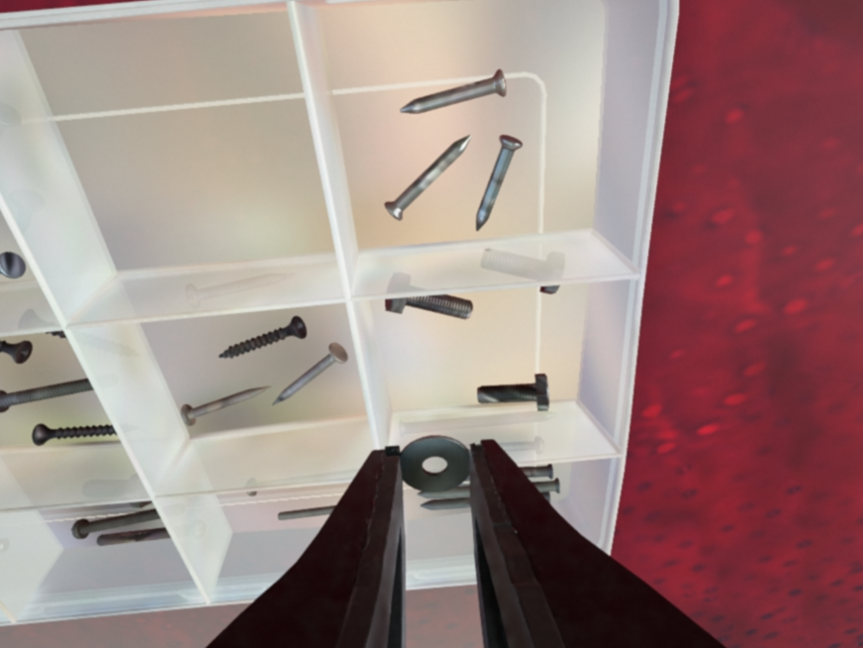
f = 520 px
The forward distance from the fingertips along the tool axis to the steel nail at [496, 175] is 4.5 cm.
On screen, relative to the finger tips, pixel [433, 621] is lower.
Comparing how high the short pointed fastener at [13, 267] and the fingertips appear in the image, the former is higher.
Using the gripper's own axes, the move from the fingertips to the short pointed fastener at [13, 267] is 9.7 cm left, 2.4 cm up and 4.4 cm forward.
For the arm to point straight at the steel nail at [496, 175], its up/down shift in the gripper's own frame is 4.4 cm up.
